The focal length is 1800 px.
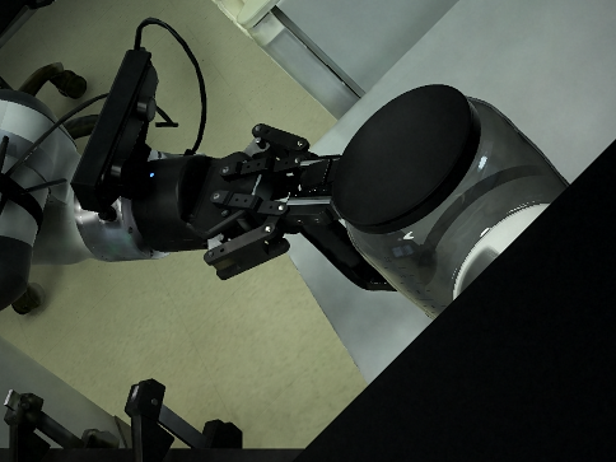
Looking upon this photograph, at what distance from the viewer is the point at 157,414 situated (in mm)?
1566

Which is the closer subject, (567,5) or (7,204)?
(7,204)

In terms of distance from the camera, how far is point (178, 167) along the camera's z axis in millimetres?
1389

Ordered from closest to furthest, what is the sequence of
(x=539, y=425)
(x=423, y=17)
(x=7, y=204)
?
(x=539, y=425), (x=7, y=204), (x=423, y=17)

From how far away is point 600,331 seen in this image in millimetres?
668

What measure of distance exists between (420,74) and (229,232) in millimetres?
434

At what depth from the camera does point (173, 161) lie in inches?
55.19

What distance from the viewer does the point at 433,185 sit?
1.235 m

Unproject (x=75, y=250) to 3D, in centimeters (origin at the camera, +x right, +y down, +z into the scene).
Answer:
(-18.7, 1.5, 145.1)

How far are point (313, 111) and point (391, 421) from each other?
2538 millimetres

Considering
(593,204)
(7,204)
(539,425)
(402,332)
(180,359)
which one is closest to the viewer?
(539,425)

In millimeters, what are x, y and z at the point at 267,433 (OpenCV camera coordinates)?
(-62, 313, 2781)

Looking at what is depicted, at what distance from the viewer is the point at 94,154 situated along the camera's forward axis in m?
1.347

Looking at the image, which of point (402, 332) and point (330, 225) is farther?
point (402, 332)

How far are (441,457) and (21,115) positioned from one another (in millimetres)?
778

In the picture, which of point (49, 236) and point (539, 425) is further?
point (49, 236)

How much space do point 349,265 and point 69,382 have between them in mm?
1928

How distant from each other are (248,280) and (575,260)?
7.784 ft

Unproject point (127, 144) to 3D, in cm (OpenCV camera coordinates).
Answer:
(-13.8, -6.6, 137.3)

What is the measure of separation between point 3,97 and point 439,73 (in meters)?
0.492

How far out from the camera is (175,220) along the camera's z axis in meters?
1.381

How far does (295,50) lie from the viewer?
1.768m

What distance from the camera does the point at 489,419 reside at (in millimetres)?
680
